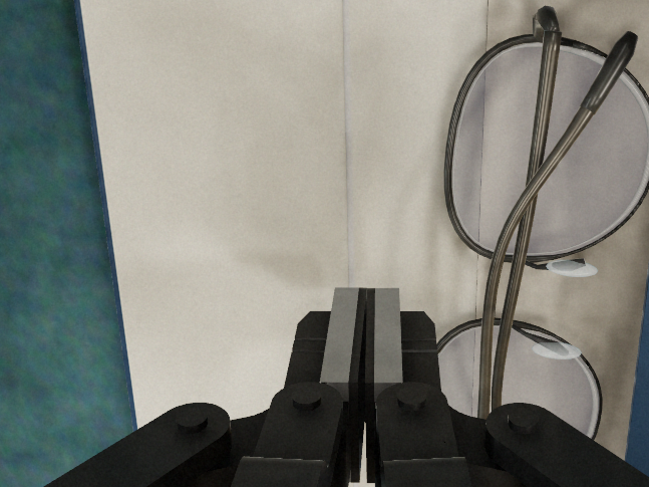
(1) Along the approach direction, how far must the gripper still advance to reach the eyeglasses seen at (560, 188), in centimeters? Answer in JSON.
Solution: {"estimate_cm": 2.5}
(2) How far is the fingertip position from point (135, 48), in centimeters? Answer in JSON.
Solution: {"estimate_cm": 7.8}
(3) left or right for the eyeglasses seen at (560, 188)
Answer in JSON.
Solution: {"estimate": "right"}
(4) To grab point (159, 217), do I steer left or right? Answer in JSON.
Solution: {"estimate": "left"}
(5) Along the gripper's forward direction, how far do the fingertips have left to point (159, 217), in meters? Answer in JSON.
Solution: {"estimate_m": 0.026}
